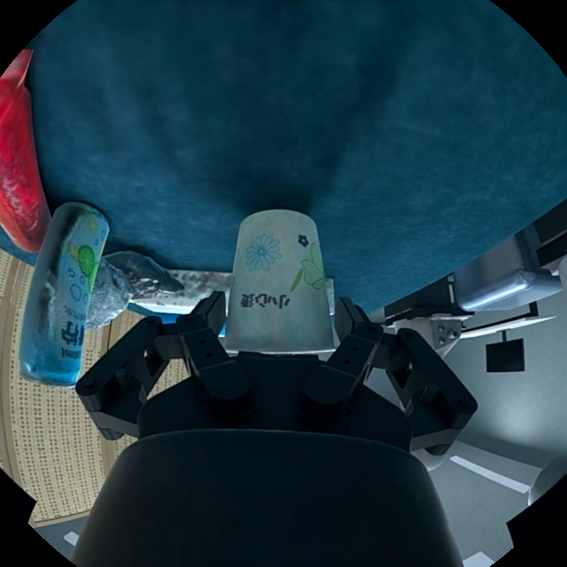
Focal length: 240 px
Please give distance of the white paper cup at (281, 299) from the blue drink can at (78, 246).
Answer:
159 mm.
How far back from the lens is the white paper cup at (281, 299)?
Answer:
120 mm.
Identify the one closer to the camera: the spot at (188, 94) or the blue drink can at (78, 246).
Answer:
The spot at (188, 94).
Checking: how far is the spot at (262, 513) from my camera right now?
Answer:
17 mm.
